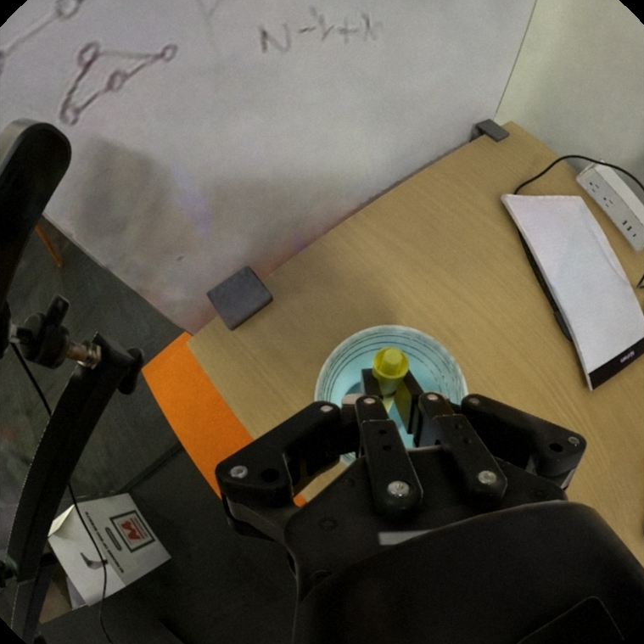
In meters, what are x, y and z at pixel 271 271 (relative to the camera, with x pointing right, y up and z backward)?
(-0.068, 0.068, -0.394)

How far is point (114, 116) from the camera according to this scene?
0.396 feet

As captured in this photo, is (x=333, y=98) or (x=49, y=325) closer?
(x=49, y=325)

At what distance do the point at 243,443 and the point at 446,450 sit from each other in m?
0.468

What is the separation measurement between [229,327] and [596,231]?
1.917 feet

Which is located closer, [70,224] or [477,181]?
[70,224]

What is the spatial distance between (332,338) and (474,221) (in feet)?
0.826

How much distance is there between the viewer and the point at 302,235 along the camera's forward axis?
0.381 m

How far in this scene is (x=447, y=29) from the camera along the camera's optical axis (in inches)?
8.22

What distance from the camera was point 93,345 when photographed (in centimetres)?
14.3

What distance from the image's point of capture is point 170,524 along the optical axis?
2.868 feet

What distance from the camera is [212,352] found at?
31.0cm

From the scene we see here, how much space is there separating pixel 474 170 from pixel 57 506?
2.073 feet

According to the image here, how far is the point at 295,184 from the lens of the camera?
294 millimetres

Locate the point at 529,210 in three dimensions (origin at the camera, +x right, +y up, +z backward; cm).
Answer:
(30.2, 16.2, -34.6)

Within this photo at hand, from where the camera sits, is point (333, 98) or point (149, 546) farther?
point (149, 546)

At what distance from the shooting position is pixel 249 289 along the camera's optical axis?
1.057 ft
